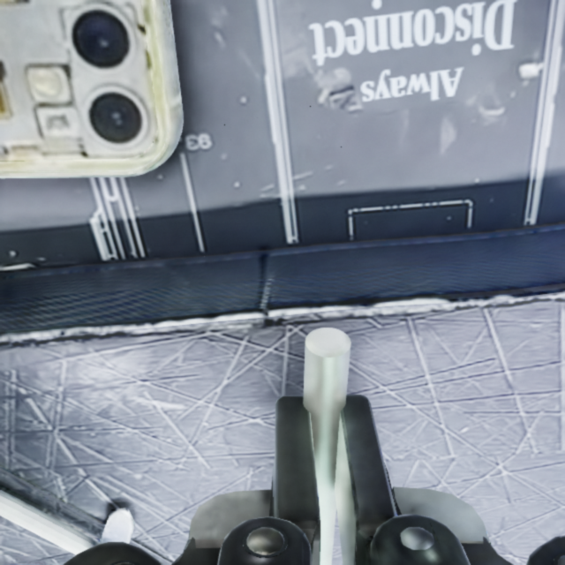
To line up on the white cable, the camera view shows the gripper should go down.
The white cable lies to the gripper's left.
